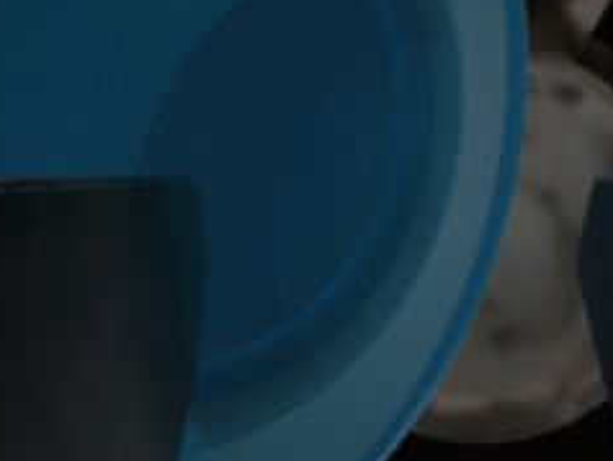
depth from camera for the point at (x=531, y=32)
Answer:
It's about 17.3 centimeters away.
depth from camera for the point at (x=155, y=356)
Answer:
It's about 7.4 centimeters away.
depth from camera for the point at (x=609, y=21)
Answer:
It's about 21.6 centimeters away.
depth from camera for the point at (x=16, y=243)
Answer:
It's about 4.5 centimeters away.
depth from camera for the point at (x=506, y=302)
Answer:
It's about 15.3 centimeters away.
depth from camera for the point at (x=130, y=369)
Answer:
It's about 6.7 centimeters away.
